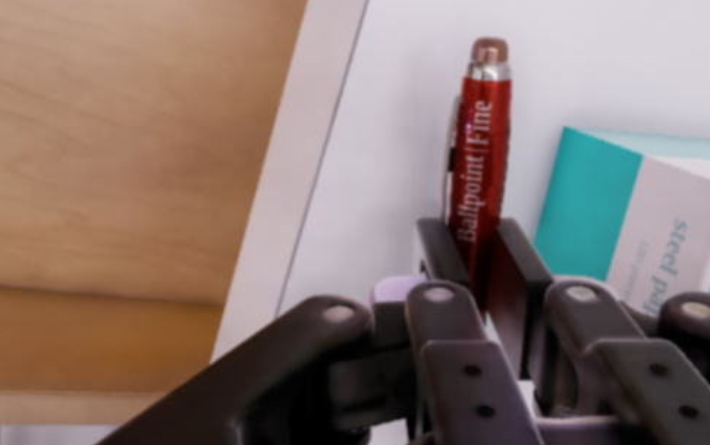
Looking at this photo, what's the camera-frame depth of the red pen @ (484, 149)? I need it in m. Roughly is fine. 0.15 m
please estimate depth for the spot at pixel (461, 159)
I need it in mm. 152 mm
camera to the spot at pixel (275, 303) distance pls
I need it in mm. 186 mm
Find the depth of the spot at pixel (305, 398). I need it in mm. 128 mm
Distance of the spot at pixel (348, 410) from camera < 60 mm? nope
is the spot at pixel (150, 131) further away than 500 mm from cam nope
